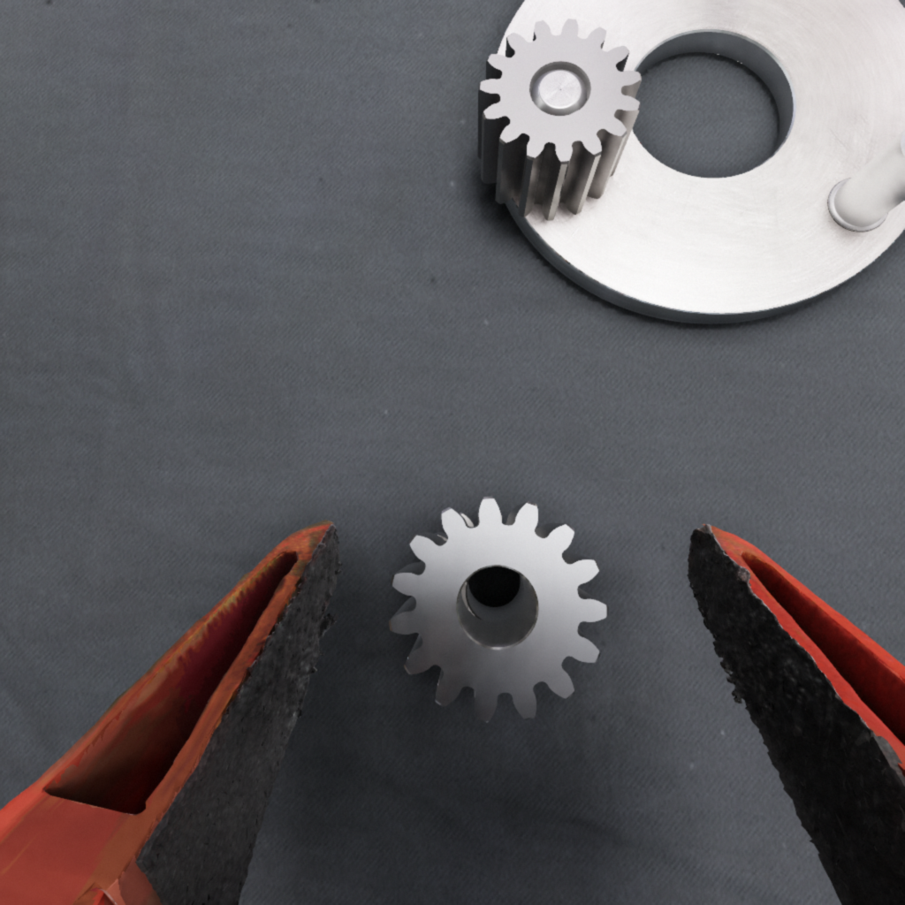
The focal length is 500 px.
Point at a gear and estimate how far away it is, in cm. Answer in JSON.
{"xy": [543, 630], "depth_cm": 9.6}
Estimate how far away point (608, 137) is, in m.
0.13
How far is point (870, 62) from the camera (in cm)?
15.5
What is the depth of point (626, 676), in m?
0.14
